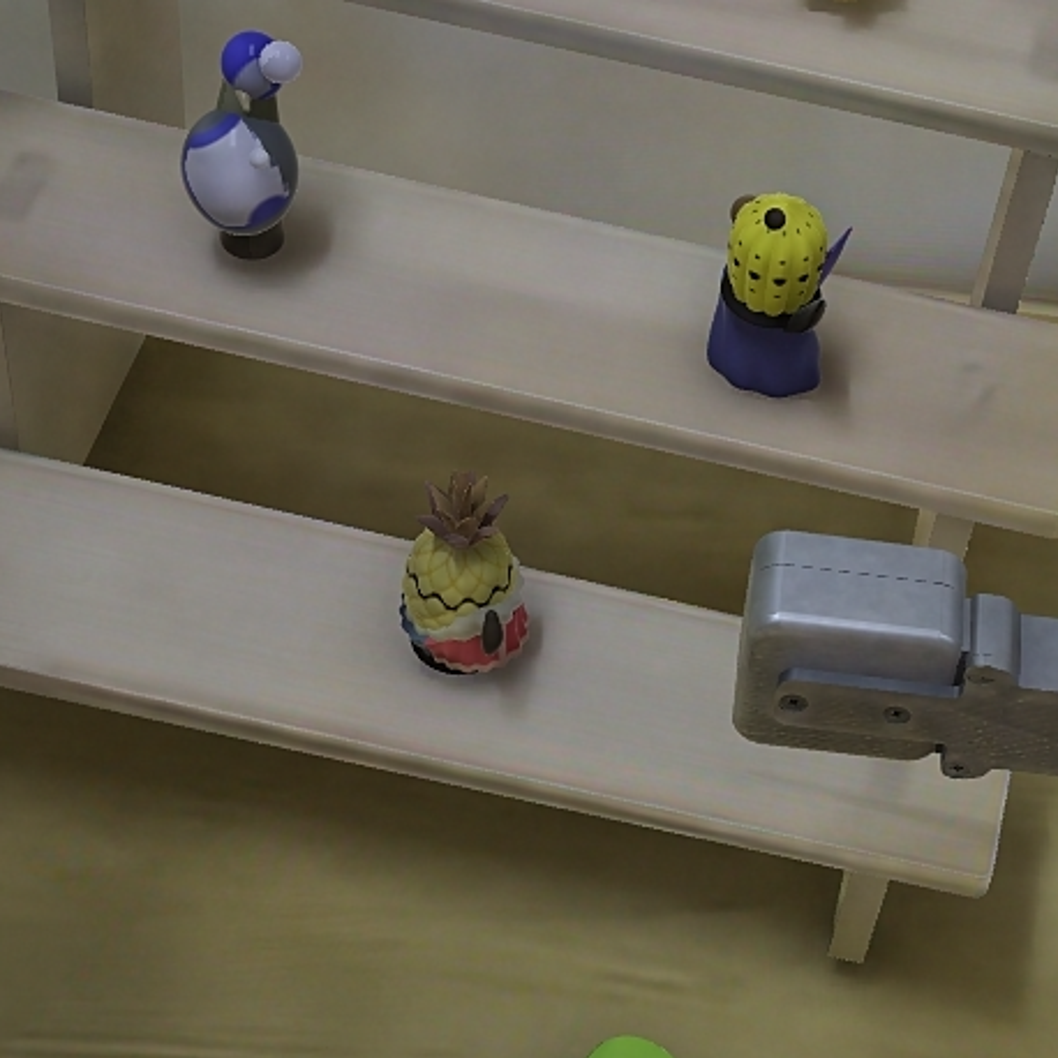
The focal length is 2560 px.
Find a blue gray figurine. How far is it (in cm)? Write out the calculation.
Position in the image: (257, 185)
Edges: (182, 143), (292, 146)
Span in the image = sqrt((292 - 182)^2 + (146 - 143)^2) = 110 px
True span ≈ 2.5 cm
Distance from the camera = focal length * true span / span in the image = 2560 * 2.5 / 110 = 58.2 cm
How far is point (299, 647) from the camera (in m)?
0.627
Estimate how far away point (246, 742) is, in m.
0.682
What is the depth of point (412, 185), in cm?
64.7
